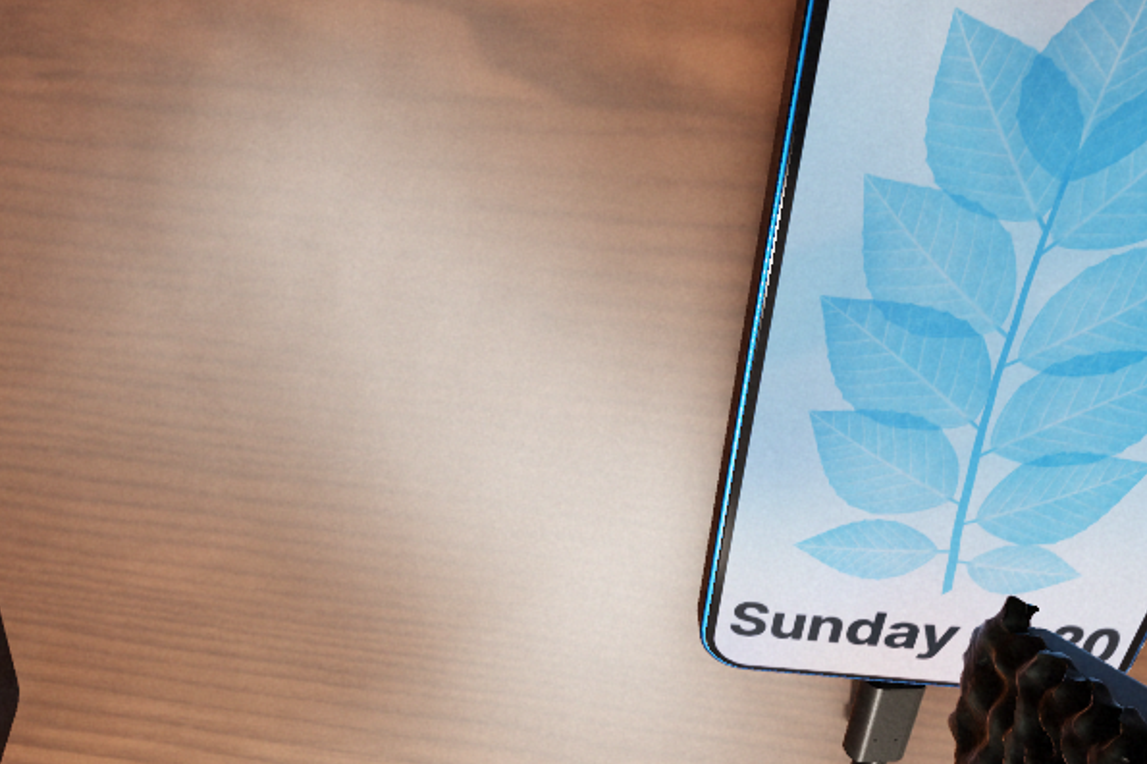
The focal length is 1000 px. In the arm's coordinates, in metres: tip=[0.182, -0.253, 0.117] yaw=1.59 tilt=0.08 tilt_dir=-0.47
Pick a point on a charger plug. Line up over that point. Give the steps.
Charger plug: pixel (874, 747)
Going straight down, the gripper lands at: (513, 287)
Gap right in the image: about 0.074 m
Gap up in the image: about -0.095 m
Image right, in the arm's axes = (cos(yaw), sin(yaw)) = (cos(1.59), sin(1.59)) = (-0.019, 1.000)
Image up, in the arm's axes = (-sin(yaw), cos(yaw)) = (-1.000, -0.019)
Move = gap right * image right + gap up * image up = 0.074 * (-0.019, 1.000) + (-0.095) * (-1.000, -0.019) = (0.094, 0.076) m
Target = tip + move = (0.182, -0.253) + (0.094, 0.076) = (0.276, -0.177) m
Distance to move = sqrt(0.094^2 + 0.076^2) = 0.121 m
Lined up already (within 0.02 m)? 0.121 >= 0.02, so no
